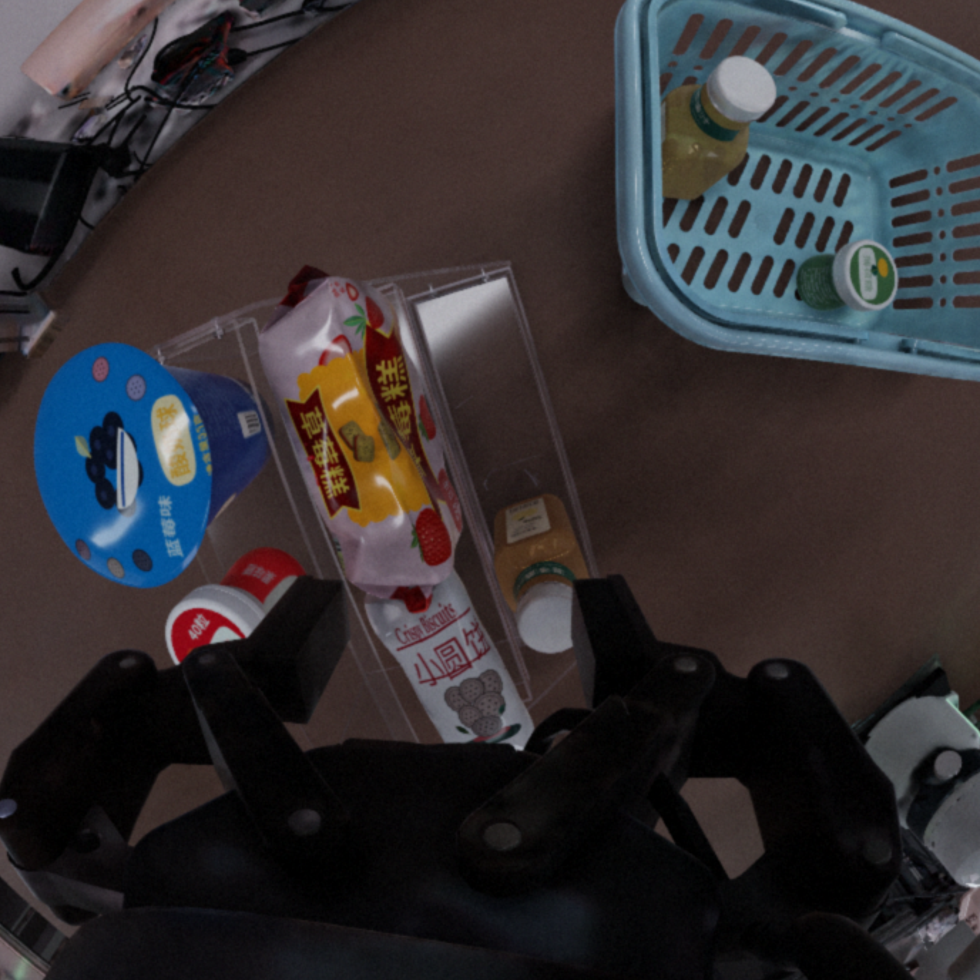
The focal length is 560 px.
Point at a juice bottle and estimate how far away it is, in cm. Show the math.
Position in the image: (540, 551)
Endpoints: (494, 565), (573, 535)
Size in pixels = √((573 - 494)² + (565 - 535)²) = 85 px
Actual size ≈ 5.6 cm
Distance = focal length · actual size / size in pixels = 560 · 5.6 / 85 = 36.9 cm
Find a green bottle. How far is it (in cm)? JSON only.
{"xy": [861, 278], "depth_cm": 34.3}
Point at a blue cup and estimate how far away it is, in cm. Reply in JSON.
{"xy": [160, 490], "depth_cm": 17.8}
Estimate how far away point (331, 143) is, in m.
0.401
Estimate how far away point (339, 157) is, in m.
0.404
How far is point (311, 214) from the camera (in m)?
0.413
